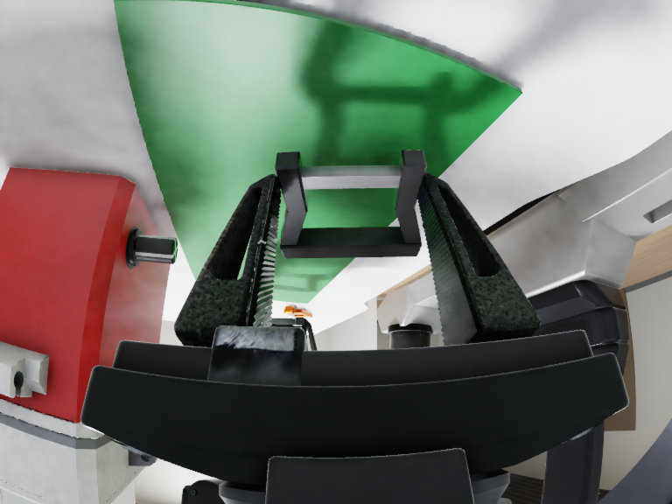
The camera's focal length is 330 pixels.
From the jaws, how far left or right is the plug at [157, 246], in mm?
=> 115 mm to the left.
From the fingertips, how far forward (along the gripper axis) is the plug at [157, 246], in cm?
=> 2.5 cm.
